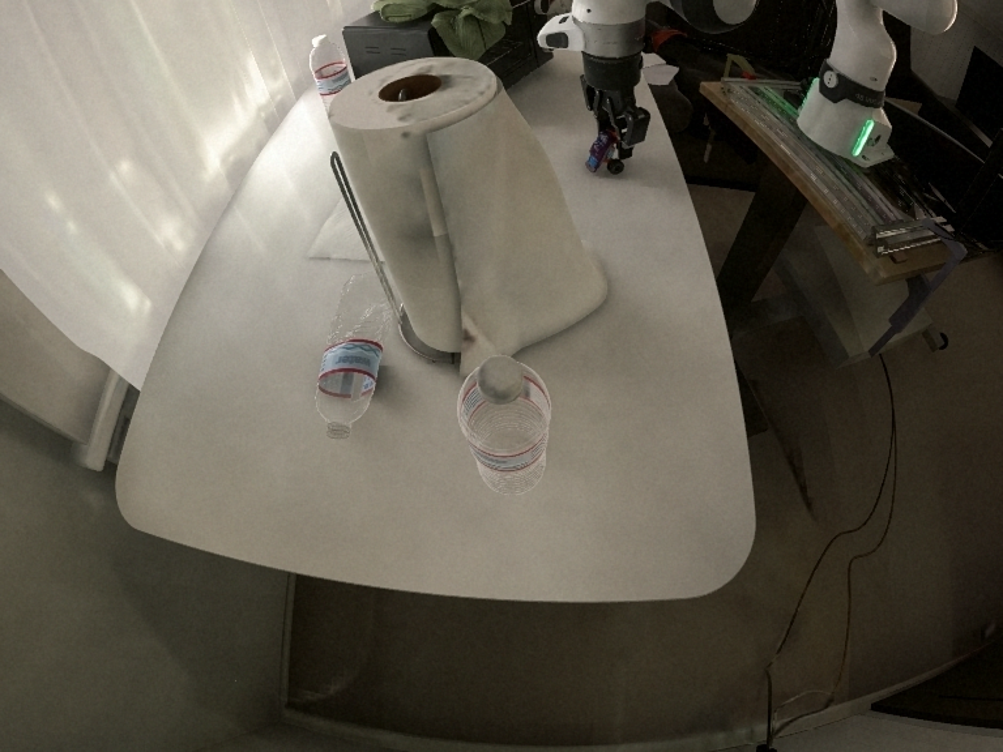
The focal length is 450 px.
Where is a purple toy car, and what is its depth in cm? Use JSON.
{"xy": [605, 152], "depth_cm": 59.5}
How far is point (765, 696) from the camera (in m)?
0.840
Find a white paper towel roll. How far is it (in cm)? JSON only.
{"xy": [503, 244], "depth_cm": 36.9}
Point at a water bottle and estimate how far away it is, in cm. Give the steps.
Location: (516, 451)
Endpoints: (461, 428), (548, 428)
Size in the image = 548 - 461 = 87 px
True size ≈ 5.8 cm
Depth = focal length × true size / size in the image = 450 × 5.8 / 87 = 30.0 cm
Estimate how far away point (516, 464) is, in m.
0.322
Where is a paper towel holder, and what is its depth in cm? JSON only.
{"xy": [396, 310], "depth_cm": 49.6}
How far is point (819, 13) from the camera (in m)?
0.594
